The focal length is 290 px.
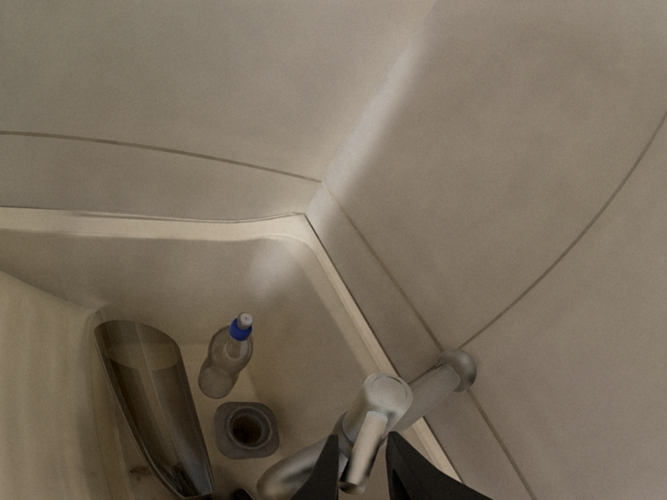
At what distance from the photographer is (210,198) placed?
31.7 cm

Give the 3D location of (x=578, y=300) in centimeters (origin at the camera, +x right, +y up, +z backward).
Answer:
(16.6, -3.4, -14.7)

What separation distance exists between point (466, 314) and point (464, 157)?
132 millimetres

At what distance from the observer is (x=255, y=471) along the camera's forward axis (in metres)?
0.345

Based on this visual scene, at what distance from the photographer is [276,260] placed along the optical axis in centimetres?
38.6

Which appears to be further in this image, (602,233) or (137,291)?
(137,291)

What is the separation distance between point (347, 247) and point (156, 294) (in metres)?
0.261

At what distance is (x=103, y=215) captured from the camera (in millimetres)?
251

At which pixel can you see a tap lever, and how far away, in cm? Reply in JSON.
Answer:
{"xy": [393, 400], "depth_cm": 10.2}

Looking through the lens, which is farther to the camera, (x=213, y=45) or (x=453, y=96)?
(x=453, y=96)

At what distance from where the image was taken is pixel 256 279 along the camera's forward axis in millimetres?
406

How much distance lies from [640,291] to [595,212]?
0.205ft

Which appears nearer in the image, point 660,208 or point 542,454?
point 660,208

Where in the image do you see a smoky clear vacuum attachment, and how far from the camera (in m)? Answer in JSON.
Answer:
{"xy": [138, 383], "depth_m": 0.274}

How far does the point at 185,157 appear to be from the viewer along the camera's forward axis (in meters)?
0.264

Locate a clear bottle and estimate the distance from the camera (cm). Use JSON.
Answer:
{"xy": [221, 370], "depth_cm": 33.4}

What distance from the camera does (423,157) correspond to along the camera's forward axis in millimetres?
256

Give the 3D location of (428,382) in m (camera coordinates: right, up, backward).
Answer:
(0.066, -0.092, -0.180)

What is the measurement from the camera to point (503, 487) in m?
0.159

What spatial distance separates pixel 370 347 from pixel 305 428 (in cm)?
17.7
